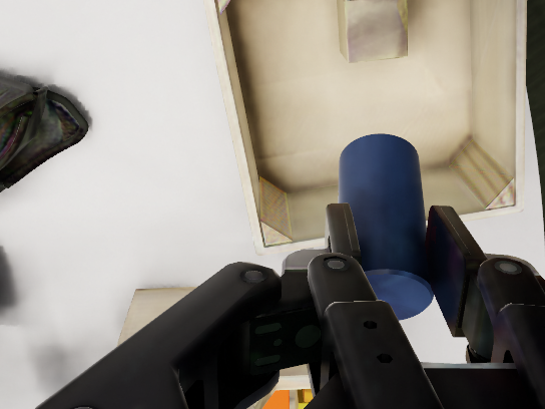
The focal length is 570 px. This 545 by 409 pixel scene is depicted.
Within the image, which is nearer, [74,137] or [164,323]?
[164,323]

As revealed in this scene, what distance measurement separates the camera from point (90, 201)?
33.0 cm

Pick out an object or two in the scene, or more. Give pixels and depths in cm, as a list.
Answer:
- block (363,26): 26.0 cm

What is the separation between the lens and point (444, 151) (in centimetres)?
31.8

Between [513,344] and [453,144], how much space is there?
0.234 meters

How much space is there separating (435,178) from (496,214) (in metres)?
0.047

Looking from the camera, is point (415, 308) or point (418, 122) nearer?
point (415, 308)

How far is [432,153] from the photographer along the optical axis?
0.318 meters

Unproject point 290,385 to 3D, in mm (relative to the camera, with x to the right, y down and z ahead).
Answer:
(9, 90, 287)

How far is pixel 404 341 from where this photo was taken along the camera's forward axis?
0.092 metres

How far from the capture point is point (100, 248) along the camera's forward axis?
34.3 cm

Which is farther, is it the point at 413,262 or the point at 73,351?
the point at 73,351

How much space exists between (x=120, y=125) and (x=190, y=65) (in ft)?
0.167

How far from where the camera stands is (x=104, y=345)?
37.4cm

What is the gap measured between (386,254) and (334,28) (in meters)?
0.161

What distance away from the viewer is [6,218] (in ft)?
1.090

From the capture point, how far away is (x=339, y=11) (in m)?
0.276

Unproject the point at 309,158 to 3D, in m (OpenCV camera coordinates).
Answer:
(0.020, -0.025, 0.317)
